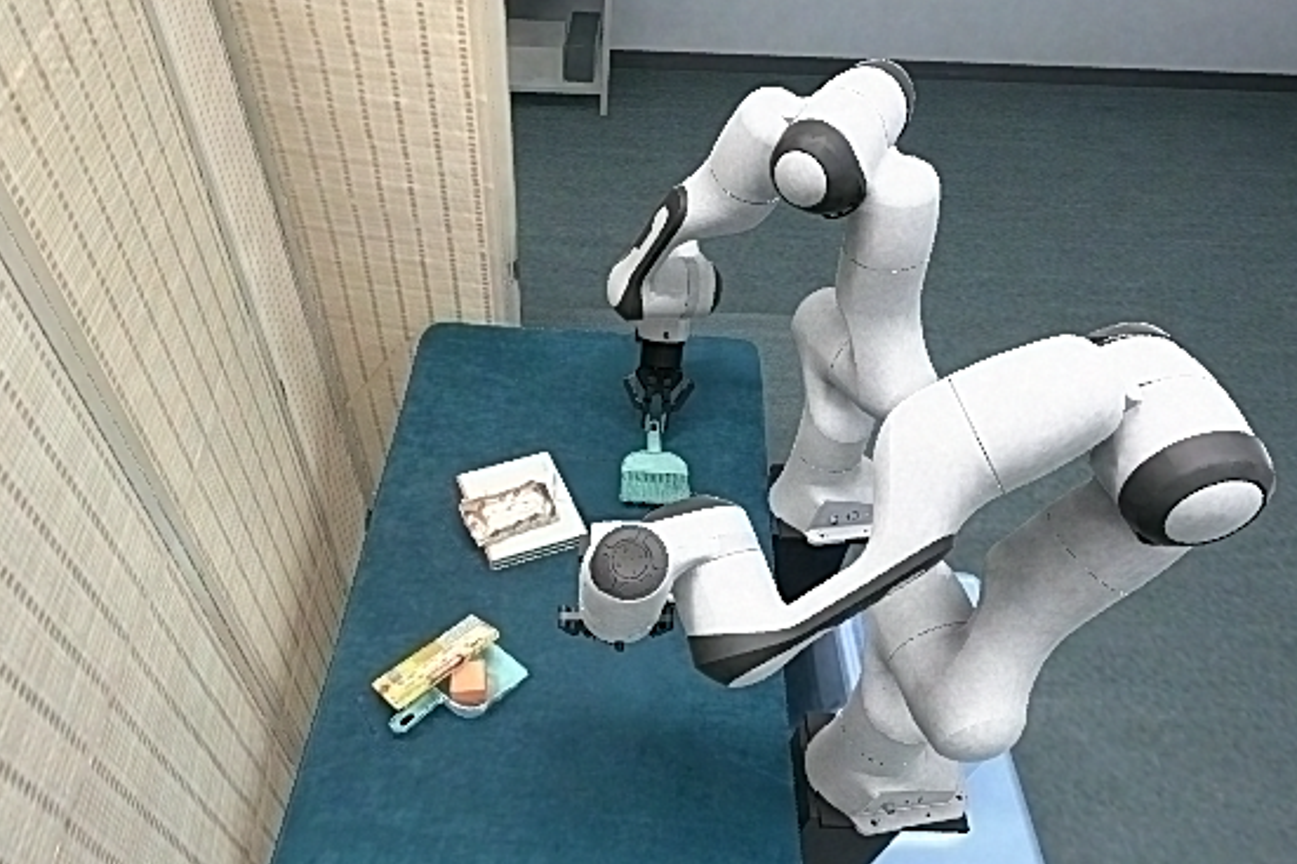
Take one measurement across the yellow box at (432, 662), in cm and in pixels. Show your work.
Real size ≈ 18.4 cm
Endpoints: (384, 697), (489, 623)
Size in the image = sqrt((489 - 384)^2 + (697 - 623)^2) = 128 px
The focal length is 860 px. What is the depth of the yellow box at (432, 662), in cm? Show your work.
Depth = focal length * real size / size in the image = 860 * 18.4 / 128 = 123.6 cm
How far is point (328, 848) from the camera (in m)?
1.140
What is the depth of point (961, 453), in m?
0.688
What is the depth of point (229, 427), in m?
1.195
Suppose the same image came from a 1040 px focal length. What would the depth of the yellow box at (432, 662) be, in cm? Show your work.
Depth = focal length * real size / size in the image = 1040 * 18.4 / 128 = 149.5 cm
